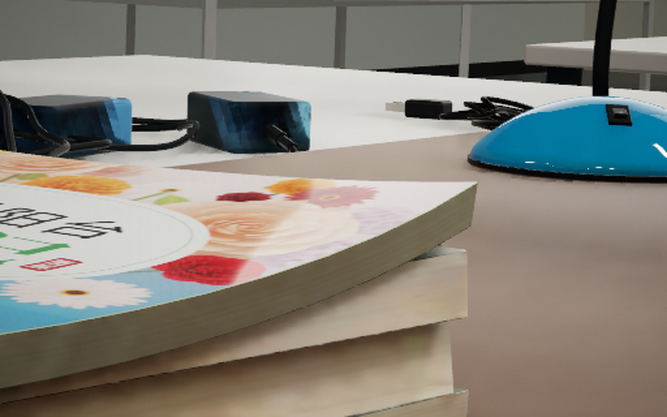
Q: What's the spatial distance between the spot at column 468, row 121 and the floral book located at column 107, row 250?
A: 110.9 cm
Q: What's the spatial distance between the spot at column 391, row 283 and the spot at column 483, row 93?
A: 138.0 cm
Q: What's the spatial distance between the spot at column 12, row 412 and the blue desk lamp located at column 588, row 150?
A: 72.4 cm
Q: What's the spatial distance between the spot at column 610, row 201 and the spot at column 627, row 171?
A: 7.7 cm
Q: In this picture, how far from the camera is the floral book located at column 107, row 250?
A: 45.9 cm
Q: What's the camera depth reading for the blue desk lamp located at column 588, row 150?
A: 110.0 cm
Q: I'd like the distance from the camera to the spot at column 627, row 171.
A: 109.1 cm
